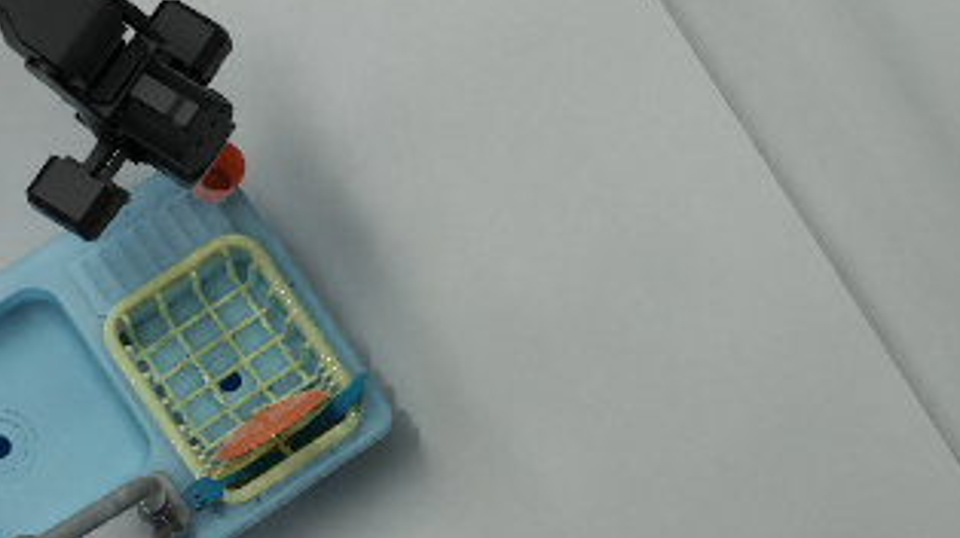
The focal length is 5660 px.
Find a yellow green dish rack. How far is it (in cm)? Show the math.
Position in the image: (340, 426)
Edges: (166, 269), (299, 468)
Size in the image = sqrt((299 - 166)^2 + (468 - 269)^2) = 239 px
Actual size ≈ 18.5 cm
Depth = focal length * actual size / size in the image = 5660 * 18.5 / 239 = 438.1 cm
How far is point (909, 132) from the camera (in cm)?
396.2
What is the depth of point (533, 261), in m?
4.472
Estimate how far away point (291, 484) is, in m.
4.321
